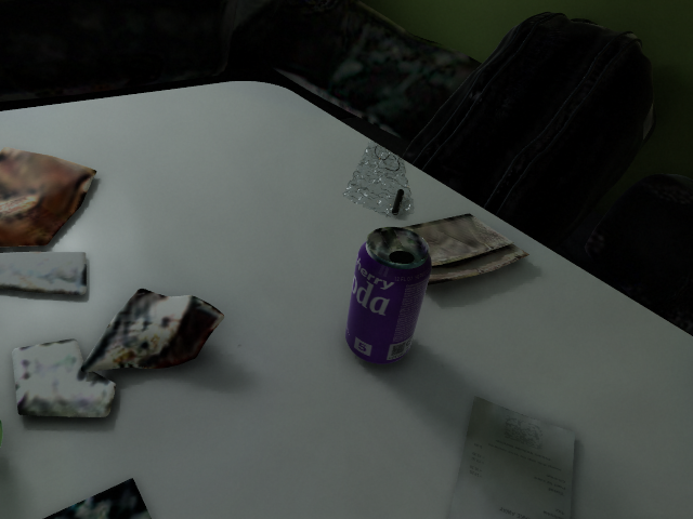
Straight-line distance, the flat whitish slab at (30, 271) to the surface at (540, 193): 73 centimeters.
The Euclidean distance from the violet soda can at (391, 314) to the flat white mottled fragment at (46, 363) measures 30 centimeters.
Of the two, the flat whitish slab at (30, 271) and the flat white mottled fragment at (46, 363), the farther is the flat whitish slab.
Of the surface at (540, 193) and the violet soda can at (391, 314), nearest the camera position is the violet soda can at (391, 314).
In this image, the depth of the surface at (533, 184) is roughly 84 centimeters.
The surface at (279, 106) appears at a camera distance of 96 centimeters.
